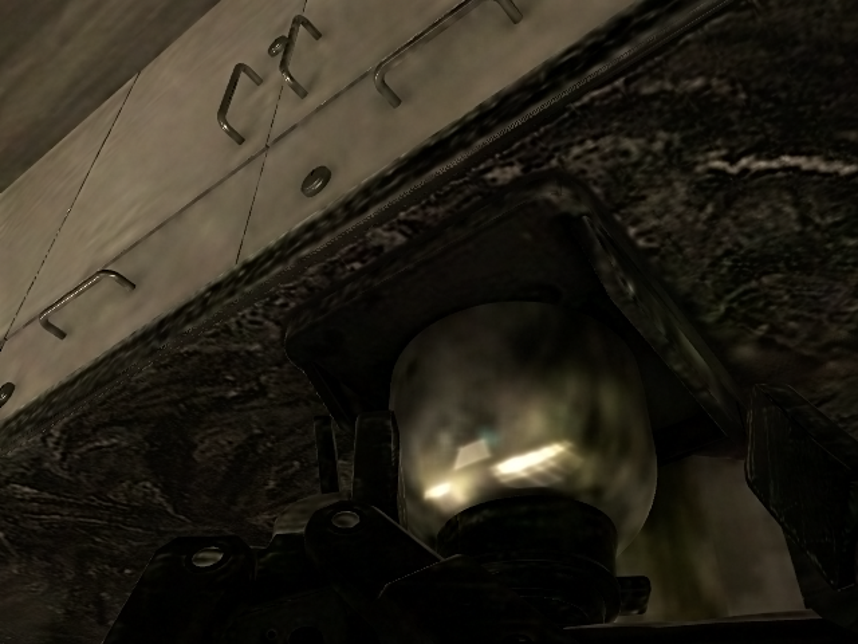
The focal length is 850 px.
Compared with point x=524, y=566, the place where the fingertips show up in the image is higher.
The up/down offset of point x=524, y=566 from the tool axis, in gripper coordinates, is 18.0 centimeters down.
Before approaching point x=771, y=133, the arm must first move 16.8 centimeters to the right and 3.2 centimeters up.
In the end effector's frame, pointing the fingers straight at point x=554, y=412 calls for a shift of 5.3 centimeters to the right and 11.4 centimeters down.
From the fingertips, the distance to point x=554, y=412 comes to 29.2 centimeters.
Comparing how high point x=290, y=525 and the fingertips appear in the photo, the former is lower.
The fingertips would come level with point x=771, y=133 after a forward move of 29.3 centimeters.
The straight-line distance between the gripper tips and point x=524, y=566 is 28.5 centimeters.
